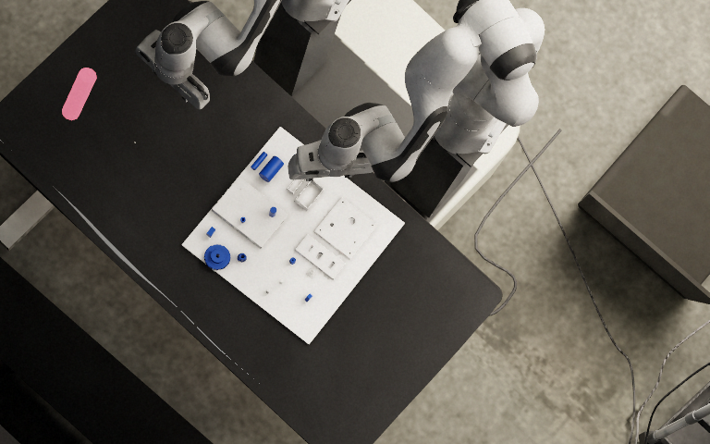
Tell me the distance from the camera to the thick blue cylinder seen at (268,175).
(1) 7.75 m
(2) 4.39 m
2
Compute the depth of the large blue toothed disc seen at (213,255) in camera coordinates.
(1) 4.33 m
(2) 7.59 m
1
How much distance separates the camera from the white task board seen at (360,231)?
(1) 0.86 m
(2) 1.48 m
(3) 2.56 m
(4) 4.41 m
4
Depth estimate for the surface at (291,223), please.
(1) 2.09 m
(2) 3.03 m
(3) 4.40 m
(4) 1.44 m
3
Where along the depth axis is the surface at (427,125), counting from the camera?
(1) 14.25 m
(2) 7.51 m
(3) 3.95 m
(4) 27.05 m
3
